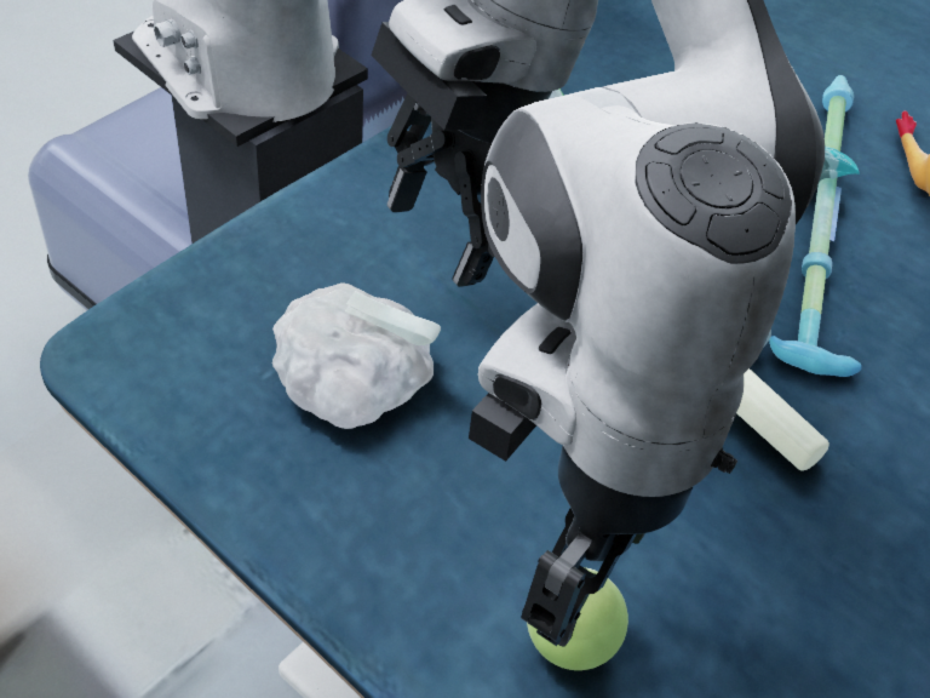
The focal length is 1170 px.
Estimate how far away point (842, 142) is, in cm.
120.5
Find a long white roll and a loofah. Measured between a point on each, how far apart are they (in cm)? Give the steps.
Long white roll: at (763, 418), depth: about 92.4 cm
Loofah: at (360, 372), depth: about 87.5 cm
Offset in the image plane: about 31.7 cm
Depth offset = 92.4 - 87.5 = 4.9 cm
Total distance = sqrt(offset in the image plane^2 + depth offset^2) = sqrt(31.7^2 + 4.9^2) = 32.1 cm
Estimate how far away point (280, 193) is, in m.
1.089
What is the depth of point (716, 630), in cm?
82.6
